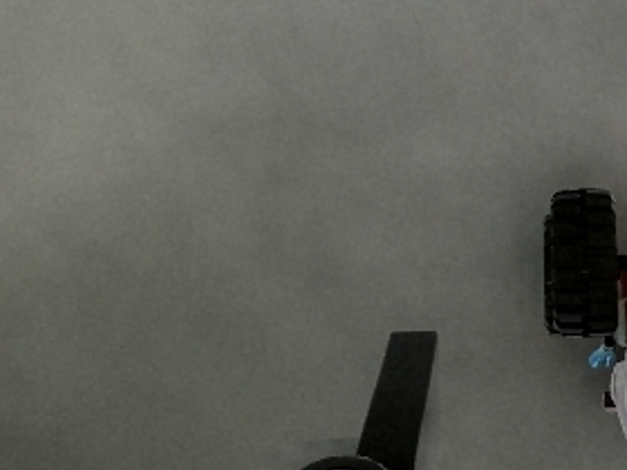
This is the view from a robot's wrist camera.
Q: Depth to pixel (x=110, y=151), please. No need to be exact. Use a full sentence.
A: Seen from the camera, pixel (x=110, y=151) lies at a depth of 25 cm.
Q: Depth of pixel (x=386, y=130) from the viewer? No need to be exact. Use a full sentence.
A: Seen from the camera, pixel (x=386, y=130) lies at a depth of 24 cm.
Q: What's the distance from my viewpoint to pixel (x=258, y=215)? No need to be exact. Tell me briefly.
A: The camera's distance to pixel (x=258, y=215) comes out to 25 cm.
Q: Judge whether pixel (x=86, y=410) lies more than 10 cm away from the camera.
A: Yes.
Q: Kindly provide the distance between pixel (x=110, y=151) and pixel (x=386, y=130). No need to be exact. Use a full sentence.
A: A straight line from pixel (x=110, y=151) to pixel (x=386, y=130) would be 6 cm long.
